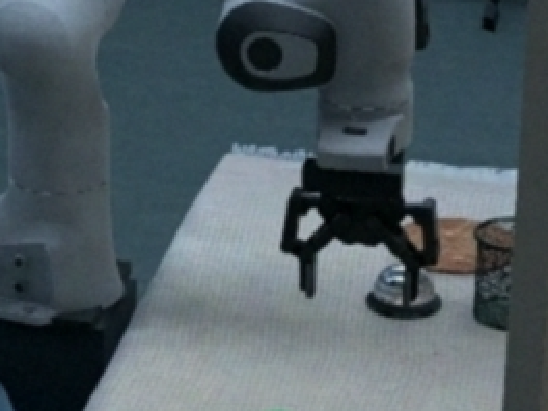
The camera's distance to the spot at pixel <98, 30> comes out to 10.8ft.
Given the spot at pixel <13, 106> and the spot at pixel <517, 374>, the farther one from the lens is the spot at pixel <13, 106>.
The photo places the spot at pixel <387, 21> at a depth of 9.0ft.
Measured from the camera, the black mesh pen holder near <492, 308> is 11.1ft away.
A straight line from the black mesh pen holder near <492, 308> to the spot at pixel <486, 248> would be 0.2ft long.
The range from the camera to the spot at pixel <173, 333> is 11.1ft.
